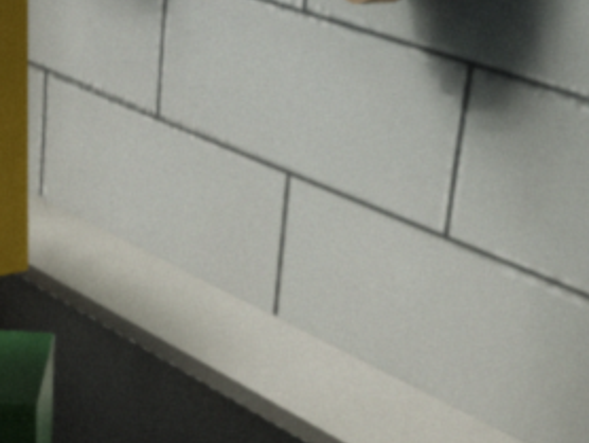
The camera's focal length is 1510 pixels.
Who is nearer to the camera, the spot at x=111, y=287 or the spot at x=515, y=45?
=> the spot at x=515, y=45
How much distance separates the camera from the spot at x=407, y=79?
=> 321 mm
Estimate depth: the spot at x=435, y=111.
=> 317 mm
How far from the camera would you say the spot at x=272, y=189 is?
=> 359 mm
Please give distance of the spot at x=515, y=45 from the spot at x=435, y=111.
=> 26 mm
How far away does the spot at x=407, y=395 sit from the point where this was shot?
=> 331 mm
